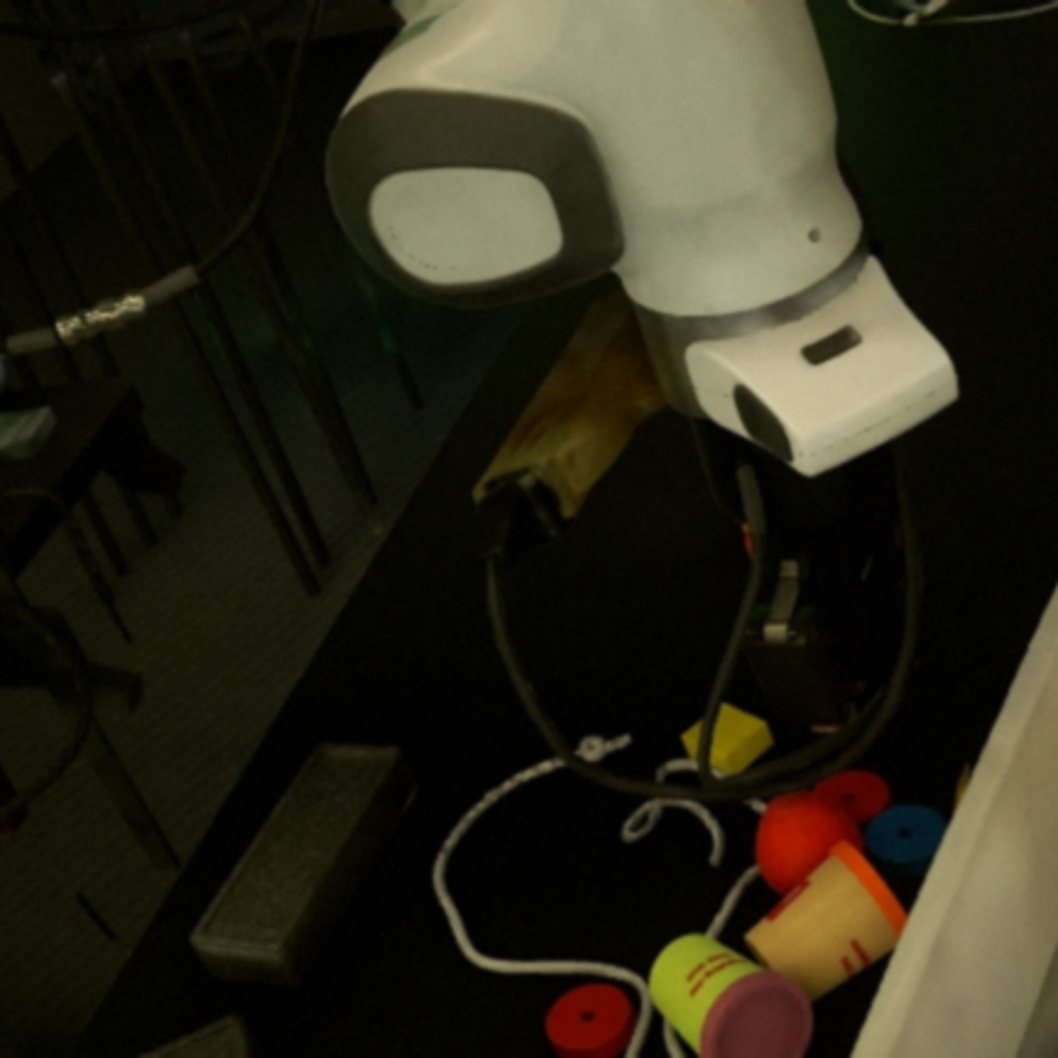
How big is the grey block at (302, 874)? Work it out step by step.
Actual span ≈ 13.1 cm
Opposite edges: (232, 981), (387, 747)
Apparent span = √((387 − 232)² + (981 − 747)²) = 281 px
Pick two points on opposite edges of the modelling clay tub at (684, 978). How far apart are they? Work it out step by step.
Actual span ≈ 3.5 cm
Opposite edges: (668, 1018), (723, 945)
Apparent span = √((723 − 668)² + (1018 − 945)²) = 91 px
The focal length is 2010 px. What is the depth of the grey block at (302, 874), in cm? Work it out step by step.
Distance = focal length × actual span ÷ apparent span = 2010 × 13.1 ÷ 281 = 93.7 cm
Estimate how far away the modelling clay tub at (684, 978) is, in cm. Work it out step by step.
Distance = focal length × actual span ÷ apparent span = 2010 × 3.5 ÷ 91 = 77.3 cm
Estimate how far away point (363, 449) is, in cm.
273.3
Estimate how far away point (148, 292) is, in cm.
80.9
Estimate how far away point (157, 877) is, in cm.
212.1
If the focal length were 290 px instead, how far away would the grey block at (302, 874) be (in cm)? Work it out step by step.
Distance = focal length × actual span ÷ apparent span = 290 × 13.1 ÷ 281 = 13.5 cm
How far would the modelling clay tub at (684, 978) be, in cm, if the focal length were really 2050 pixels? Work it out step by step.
Distance = focal length × actual span ÷ apparent span = 2050 × 3.5 ÷ 91 = 78.8 cm
